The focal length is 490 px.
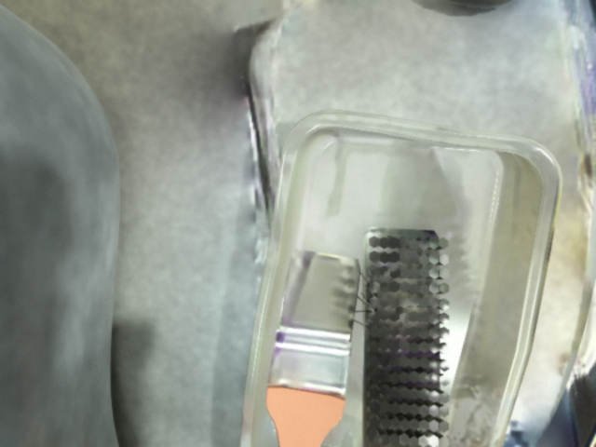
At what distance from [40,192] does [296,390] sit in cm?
14.1

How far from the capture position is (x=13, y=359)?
13.8cm

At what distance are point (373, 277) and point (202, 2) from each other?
0.152 meters

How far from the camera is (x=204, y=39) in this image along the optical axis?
0.775ft

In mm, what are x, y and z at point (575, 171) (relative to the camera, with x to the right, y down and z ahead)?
(131, -24, 233)

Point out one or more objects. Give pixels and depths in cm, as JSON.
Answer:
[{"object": "wire brush", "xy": [386, 407], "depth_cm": 21.5}, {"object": "orange handled paint brush", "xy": [316, 331], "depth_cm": 23.4}]

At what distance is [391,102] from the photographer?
0.771ft

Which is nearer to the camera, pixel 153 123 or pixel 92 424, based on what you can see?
pixel 92 424

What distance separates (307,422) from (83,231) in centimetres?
13.0

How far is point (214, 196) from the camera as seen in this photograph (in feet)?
0.815

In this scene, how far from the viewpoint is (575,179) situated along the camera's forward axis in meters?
0.234

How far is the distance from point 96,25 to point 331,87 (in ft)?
0.385

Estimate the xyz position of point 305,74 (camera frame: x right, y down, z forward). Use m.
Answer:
(0.004, -0.071, 0.236)

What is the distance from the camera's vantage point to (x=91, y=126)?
7.73 inches

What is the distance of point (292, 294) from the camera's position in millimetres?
236

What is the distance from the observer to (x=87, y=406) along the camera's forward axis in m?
0.200

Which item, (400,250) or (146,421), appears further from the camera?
(146,421)
